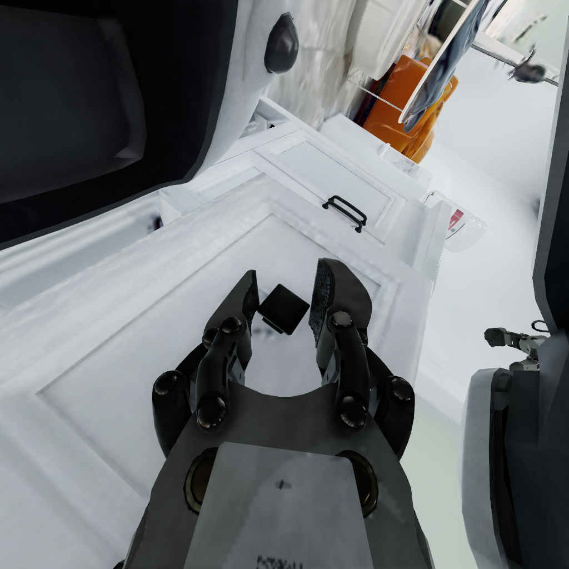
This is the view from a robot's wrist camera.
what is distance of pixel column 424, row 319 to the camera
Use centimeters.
17.3 cm.
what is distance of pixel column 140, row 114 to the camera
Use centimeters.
26.8 cm.
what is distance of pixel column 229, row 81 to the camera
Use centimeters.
21.5 cm.
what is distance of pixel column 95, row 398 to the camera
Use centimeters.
9.9 cm.
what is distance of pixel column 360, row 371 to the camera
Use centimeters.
6.6 cm.
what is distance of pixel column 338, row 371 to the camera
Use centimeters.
7.2 cm.
